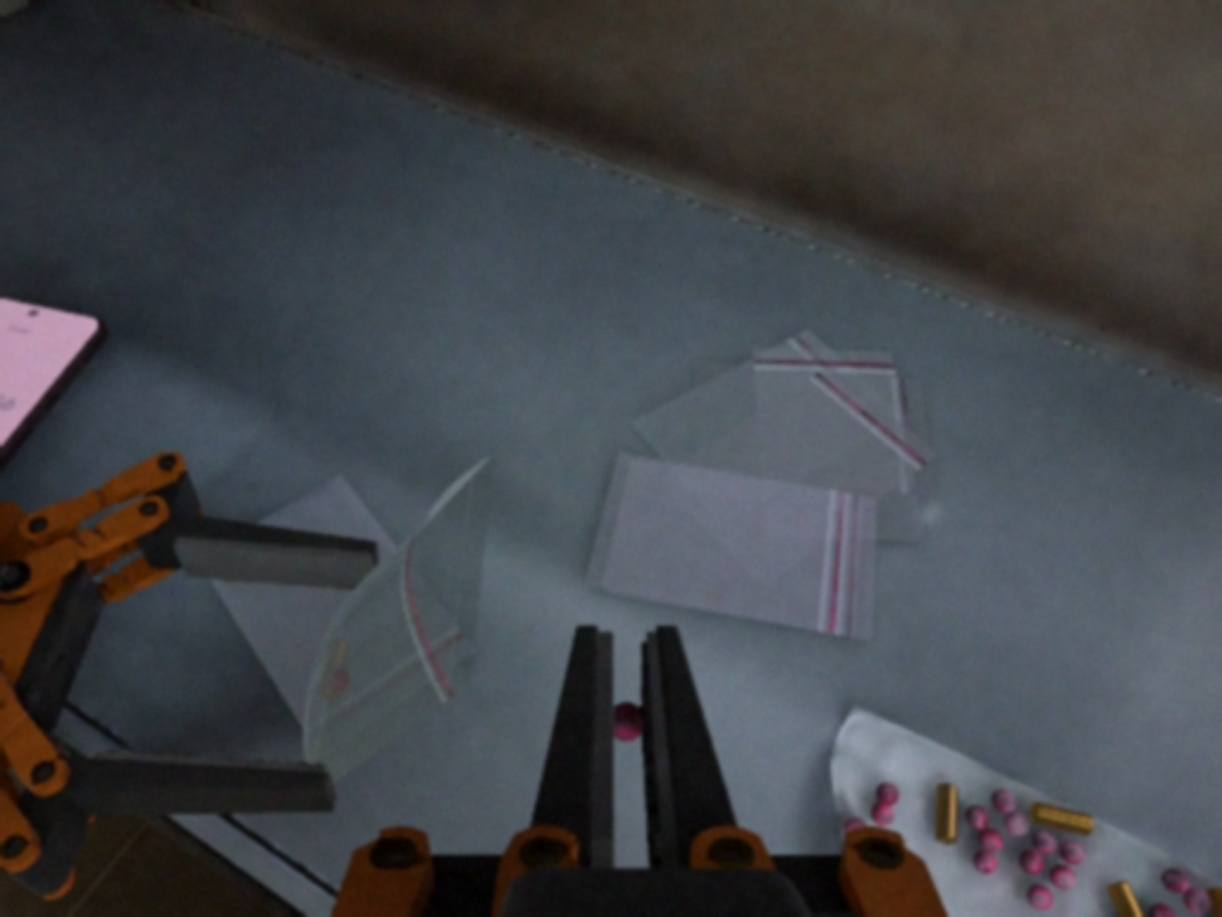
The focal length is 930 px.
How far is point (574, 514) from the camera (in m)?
0.404
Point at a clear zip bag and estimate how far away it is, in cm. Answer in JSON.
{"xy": [430, 614], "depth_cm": 22.4}
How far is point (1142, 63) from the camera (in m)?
0.542
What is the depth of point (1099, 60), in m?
0.553
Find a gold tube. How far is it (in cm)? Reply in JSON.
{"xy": [1075, 822], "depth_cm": 31.9}
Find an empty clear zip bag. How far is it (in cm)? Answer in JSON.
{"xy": [867, 536], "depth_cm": 39.1}
